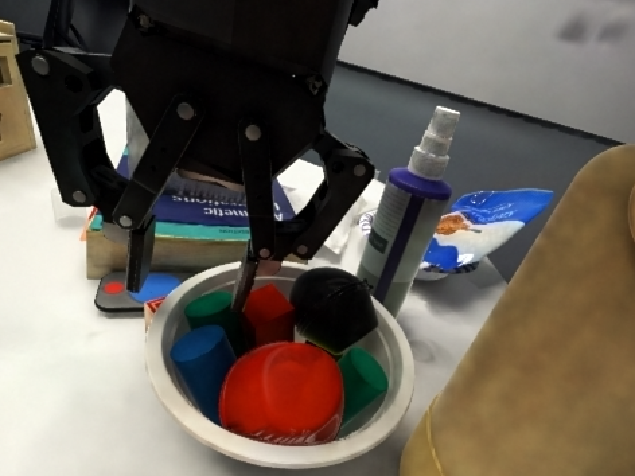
> Which one is closer up, pixel <303, 425> or the spray bottle at <398, 205>? Answer in a sentence.
That's pixel <303, 425>.
> Work out how far the spray bottle at <398, 205> is from pixel <382, 127>. Give it in m. Answer in a sentence.
My estimate is 1.540 m.
> At what distance from the camera does pixel <393, 453> appear? Give it in m. Tell me briefly.
Close to 0.216 m.
> I want to know how far pixel <163, 108> is from pixel <393, 453>. Give it in m. Tell me briefly.
Looks like 0.230 m.
> What's the as-the-crow-flies distance from pixel <303, 425> to pixel <464, 311>? Give it in m. Tell me briefly.
approx 0.285 m
> Depth to pixel <464, 311>, please. Give it in m. Tell me briefly.
0.376 m or so.
